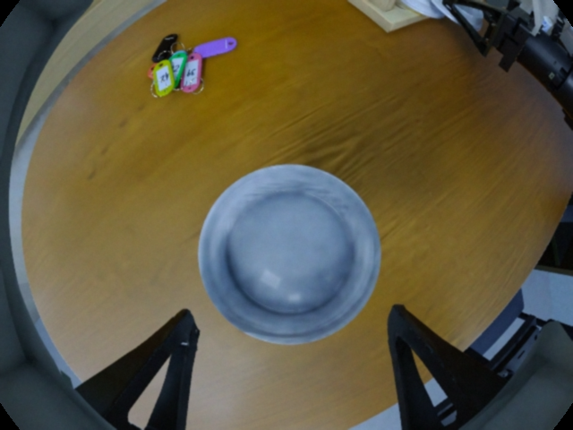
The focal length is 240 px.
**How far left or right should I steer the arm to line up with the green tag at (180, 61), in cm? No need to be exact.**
11 cm to the left to line up with the green tag at (180, 61).

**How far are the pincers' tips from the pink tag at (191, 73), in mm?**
237 mm away.

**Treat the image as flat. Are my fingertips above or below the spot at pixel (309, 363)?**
The fingertips appear above the spot at pixel (309, 363) in the image.

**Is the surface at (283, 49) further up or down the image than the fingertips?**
The surface at (283, 49) is further up in the image.

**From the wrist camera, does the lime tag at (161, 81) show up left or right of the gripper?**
It's left for the lime tag at (161, 81).

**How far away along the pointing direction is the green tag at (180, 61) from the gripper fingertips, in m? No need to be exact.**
Around 0.18 m forward.

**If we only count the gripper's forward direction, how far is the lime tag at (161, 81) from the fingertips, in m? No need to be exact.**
0.17 m ahead.

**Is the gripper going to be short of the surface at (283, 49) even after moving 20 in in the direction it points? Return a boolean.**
false

